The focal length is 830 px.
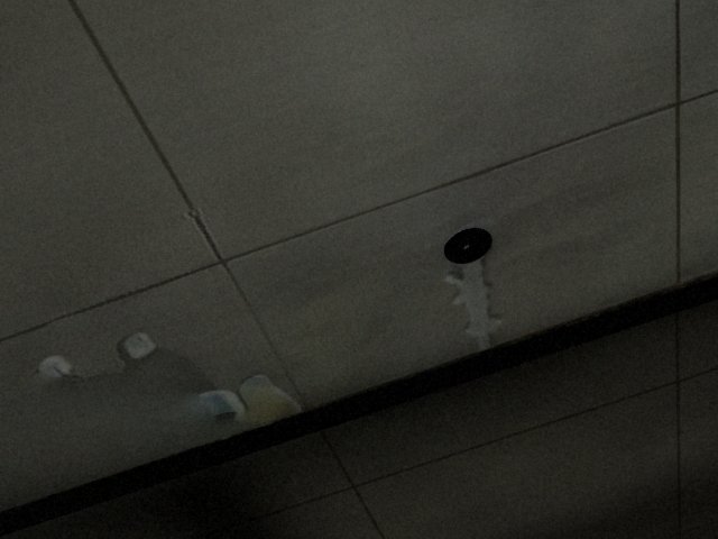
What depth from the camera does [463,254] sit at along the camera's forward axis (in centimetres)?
97.7

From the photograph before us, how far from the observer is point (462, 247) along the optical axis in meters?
0.970

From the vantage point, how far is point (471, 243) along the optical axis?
96.7 cm

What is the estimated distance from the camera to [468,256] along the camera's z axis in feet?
3.219

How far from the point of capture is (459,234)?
95.3 cm

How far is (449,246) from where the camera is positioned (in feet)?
3.162

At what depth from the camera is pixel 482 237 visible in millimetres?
964

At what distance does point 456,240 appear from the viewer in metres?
0.960

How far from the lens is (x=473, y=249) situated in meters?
0.975

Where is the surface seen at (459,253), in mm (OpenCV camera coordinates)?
(119, -19, 975)
